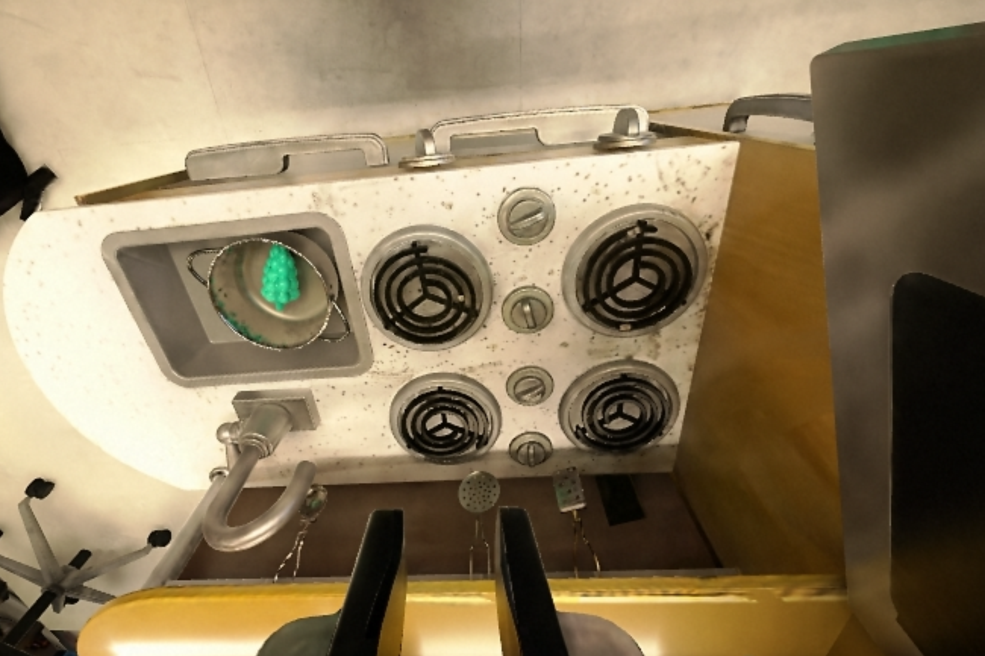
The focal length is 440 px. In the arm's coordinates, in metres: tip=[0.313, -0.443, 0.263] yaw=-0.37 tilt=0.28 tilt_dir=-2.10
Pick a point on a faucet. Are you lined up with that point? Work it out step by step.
Faucet: pixel (275, 421)
Spot straight below the gripper: (471, 205)
Gap right in the image ≈ -0.214 m
Gap up in the image ≈ -0.227 m
Image right, in the arm's axes = (cos(yaw), sin(yaw)) = (cos(-0.37), sin(-0.37)) = (0.932, -0.362)
Image up, in the arm's axes = (-sin(yaw), cos(yaw)) = (0.362, 0.932)
Move = gap right * image right + gap up * image up = -0.214 * (0.932, -0.362) + (-0.227) * (0.362, 0.932) = (-0.282, -0.134) m
New position = tip + move = (0.313, -0.443) + (-0.282, -0.134) = (0.031, -0.577) m
Distance to move = sqrt((-0.282)^2 + (-0.134)^2) = 0.312 m
Lined up (within 0.02 m)? 0.312 >= 0.02, so no
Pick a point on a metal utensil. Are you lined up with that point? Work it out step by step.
Metal utensil: pixel (484, 487)
Spot straight below the gripper: (471, 205)
Gap right in the image ≈ 0.020 m
Gap up in the image ≈ -0.288 m
Image right, in the arm's axes = (cos(yaw), sin(yaw)) = (cos(-0.37), sin(-0.37)) = (0.932, -0.362)
Image up, in the arm's axes = (-sin(yaw), cos(yaw)) = (0.362, 0.932)
Move = gap right * image right + gap up * image up = 0.020 * (0.932, -0.362) + (-0.288) * (0.362, 0.932) = (-0.086, -0.276) m
New position = tip + move = (0.313, -0.443) + (-0.086, -0.276) = (0.227, -0.719) m
Distance to move = sqrt((-0.086)^2 + (-0.276)^2) = 0.289 m
Lined up (within 0.02 m)? 0.289 >= 0.02, so no
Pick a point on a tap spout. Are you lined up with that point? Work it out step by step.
Tap spout: pixel (252, 531)
Spot straight below the gripper: (471, 205)
Gap right in the image ≈ -0.172 m
Gap up in the image ≈ -0.218 m
Image right, in the arm's axes = (cos(yaw), sin(yaw)) = (cos(-0.37), sin(-0.37)) = (0.932, -0.362)
Image up, in the arm's axes = (-sin(yaw), cos(yaw)) = (0.362, 0.932)
Move = gap right * image right + gap up * image up = -0.172 * (0.932, -0.362) + (-0.218) * (0.362, 0.932) = (-0.239, -0.141) m
New position = tip + move = (0.313, -0.443) + (-0.239, -0.141) = (0.074, -0.584) m
Distance to move = sqrt((-0.239)^2 + (-0.141)^2) = 0.277 m
Lined up (within 0.02 m)? 0.277 >= 0.02, so no
